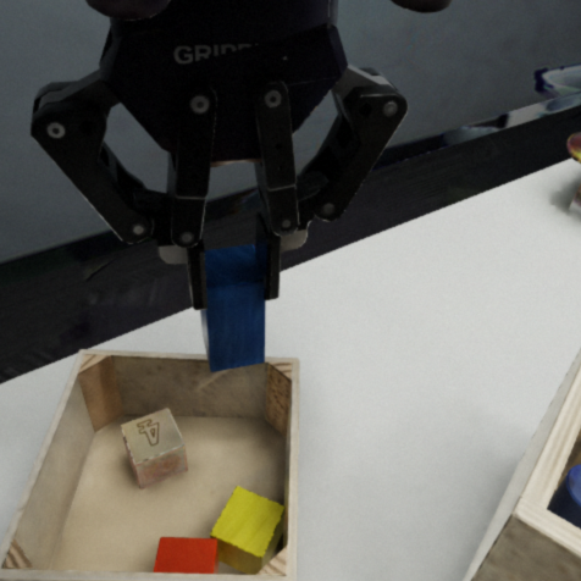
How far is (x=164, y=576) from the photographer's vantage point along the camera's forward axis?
250 mm

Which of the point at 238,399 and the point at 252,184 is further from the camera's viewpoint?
the point at 252,184

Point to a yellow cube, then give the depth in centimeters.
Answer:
[241,527], 29.7 centimeters

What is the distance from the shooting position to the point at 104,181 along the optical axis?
0.673 ft

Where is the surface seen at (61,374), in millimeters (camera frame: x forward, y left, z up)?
(407, 160, -58)

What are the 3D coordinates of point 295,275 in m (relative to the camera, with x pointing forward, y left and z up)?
(0.499, -0.005, 0.013)

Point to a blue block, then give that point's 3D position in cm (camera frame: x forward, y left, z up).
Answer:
(232, 317), at (27.4, 2.7, -1.3)

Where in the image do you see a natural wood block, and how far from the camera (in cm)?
(160,449), 32.8 cm

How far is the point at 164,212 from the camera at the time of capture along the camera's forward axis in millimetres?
227

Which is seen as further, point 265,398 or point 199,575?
point 265,398

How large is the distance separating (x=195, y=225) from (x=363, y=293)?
0.278 meters

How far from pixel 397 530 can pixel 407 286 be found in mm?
219

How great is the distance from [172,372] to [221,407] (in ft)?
0.140

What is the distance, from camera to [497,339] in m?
0.451

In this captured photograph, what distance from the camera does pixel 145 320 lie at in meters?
1.485

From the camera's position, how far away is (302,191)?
0.791ft

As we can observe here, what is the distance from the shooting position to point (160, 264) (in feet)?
5.433

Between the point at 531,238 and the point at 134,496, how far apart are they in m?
0.427

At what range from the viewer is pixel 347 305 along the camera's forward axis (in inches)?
18.62

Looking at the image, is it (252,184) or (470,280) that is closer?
(470,280)
